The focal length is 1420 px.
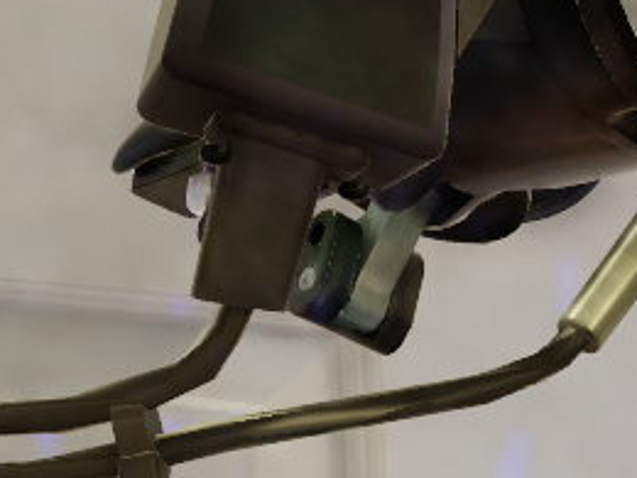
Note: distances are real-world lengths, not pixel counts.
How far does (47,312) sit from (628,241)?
304mm

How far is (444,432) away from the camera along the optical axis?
47.0 centimetres

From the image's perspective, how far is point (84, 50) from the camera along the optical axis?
1.423ft

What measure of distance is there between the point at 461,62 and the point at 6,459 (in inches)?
12.73

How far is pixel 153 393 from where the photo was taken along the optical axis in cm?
19.7

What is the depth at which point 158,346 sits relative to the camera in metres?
0.494

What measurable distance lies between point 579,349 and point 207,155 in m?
0.075

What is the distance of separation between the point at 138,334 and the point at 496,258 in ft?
0.444

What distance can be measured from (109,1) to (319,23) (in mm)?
247

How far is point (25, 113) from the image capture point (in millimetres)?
450

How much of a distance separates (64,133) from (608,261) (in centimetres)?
25.2

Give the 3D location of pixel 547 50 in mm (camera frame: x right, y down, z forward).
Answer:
(40, -33, 249)

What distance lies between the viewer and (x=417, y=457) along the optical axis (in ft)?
1.569

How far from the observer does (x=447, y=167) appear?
0.285 m

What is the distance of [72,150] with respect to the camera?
45.3cm

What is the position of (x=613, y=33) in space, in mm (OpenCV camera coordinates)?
(49, -34, 238)

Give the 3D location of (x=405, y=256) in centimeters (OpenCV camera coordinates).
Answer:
(1.8, 0.4, 30.1)

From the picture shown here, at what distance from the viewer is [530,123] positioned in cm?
26.3
